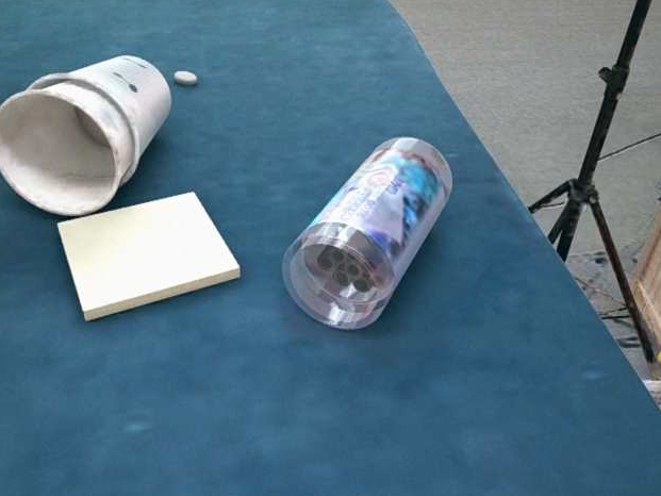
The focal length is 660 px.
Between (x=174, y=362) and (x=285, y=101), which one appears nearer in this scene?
(x=174, y=362)

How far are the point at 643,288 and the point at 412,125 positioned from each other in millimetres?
1079

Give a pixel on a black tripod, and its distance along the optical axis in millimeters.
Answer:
(585, 185), 1115 millimeters

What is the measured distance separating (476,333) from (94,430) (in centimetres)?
17.7

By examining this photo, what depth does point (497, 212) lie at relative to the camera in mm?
404

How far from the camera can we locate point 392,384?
0.963 ft

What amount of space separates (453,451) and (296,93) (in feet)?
1.113

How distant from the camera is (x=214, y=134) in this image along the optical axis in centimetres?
46.8

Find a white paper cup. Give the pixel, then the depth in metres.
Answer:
[138, 76], 0.413 metres

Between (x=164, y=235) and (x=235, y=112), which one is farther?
(x=235, y=112)

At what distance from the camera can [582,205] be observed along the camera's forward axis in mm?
1133

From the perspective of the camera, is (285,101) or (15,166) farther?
(285,101)

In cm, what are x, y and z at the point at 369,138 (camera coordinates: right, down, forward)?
(2.8, -7.8, 47.1)

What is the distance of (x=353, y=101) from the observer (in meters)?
0.518

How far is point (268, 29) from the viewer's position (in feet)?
2.088

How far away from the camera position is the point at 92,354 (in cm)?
30.1

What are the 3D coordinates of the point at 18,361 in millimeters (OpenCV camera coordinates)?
(-139, 51, 297)

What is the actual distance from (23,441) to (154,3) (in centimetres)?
53.6

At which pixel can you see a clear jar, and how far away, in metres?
(400,189), 0.328 metres

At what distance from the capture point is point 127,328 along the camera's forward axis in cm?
31.5
